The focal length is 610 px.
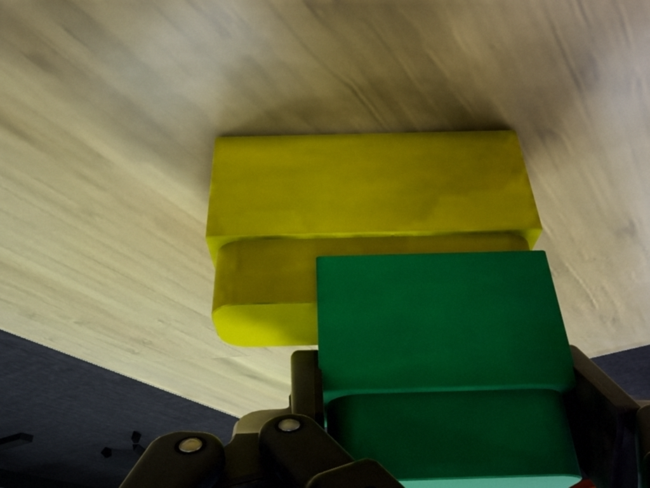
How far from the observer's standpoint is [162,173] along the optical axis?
0.205m

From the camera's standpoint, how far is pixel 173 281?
26.6cm

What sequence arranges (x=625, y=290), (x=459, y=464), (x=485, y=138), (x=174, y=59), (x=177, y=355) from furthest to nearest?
(x=177, y=355)
(x=625, y=290)
(x=485, y=138)
(x=174, y=59)
(x=459, y=464)

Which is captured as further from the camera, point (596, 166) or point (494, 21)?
point (596, 166)

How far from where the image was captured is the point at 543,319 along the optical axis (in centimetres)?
15.5

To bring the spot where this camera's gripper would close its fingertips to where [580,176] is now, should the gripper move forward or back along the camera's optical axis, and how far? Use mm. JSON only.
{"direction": "forward", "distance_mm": 43}

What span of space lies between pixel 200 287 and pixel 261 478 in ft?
0.546

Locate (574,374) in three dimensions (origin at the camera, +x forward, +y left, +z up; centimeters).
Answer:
(14.8, -6.1, -3.2)

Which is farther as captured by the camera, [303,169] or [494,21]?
[303,169]

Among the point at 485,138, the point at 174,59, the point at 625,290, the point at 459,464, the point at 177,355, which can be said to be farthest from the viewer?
the point at 177,355

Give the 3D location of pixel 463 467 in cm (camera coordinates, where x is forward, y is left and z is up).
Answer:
(13.8, -3.2, -5.1)

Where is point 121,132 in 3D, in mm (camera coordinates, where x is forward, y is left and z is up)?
(188, 63, 35)

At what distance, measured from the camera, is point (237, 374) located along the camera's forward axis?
0.359 metres

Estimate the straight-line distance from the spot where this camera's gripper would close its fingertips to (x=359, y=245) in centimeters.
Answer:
4.2

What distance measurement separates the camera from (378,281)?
0.161 metres

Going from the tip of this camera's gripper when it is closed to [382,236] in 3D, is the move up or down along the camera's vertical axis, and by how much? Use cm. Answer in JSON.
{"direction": "up", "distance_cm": 3.9}

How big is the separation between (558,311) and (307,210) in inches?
2.87

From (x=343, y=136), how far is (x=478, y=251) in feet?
0.182

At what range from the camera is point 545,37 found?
16.2 cm

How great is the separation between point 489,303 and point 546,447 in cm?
3.7

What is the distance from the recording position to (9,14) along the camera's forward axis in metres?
0.152

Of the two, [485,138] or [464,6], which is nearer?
[464,6]

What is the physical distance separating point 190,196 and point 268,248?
6.0 centimetres

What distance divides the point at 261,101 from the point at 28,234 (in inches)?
4.54

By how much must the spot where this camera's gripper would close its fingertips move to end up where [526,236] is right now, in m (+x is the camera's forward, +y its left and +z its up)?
(0.004, -0.028, 0.039)

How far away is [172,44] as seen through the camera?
161 millimetres

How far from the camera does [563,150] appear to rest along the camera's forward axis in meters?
0.201
